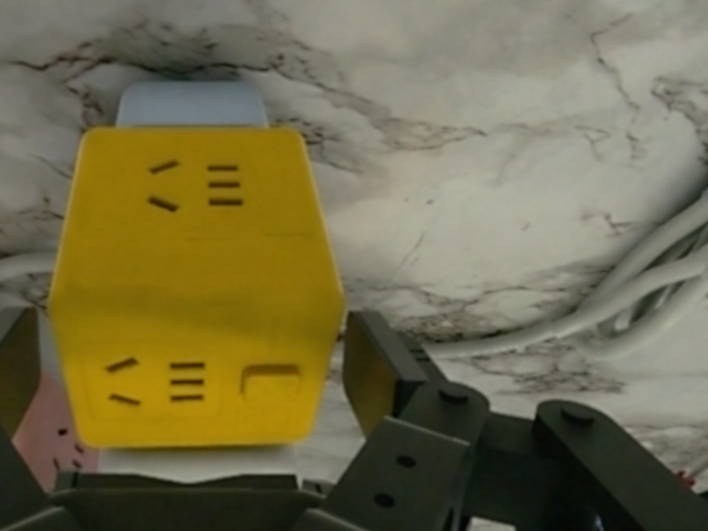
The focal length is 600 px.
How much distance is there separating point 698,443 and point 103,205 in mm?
452

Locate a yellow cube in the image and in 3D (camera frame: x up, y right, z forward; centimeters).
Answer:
(231, 218), at (1.0, -2.8, 12.9)

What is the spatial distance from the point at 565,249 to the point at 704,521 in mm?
189

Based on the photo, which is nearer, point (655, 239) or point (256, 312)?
point (256, 312)

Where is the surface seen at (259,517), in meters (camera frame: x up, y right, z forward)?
(-0.032, -0.013, 0.078)

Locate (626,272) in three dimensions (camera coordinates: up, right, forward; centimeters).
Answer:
(-0.2, 10.5, 28.1)

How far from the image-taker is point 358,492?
7.7cm

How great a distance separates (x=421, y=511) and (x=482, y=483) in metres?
0.038

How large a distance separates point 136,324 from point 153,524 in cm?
4.9

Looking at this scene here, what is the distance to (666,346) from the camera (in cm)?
35.2

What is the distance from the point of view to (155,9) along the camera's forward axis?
0.152 m

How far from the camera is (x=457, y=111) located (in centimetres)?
20.3

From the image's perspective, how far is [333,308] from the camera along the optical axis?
123mm

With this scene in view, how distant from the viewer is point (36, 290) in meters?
0.226

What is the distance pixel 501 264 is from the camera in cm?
27.2

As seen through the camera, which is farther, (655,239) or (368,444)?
(655,239)

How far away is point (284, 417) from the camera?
15.0 cm

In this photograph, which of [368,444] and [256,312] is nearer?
[368,444]
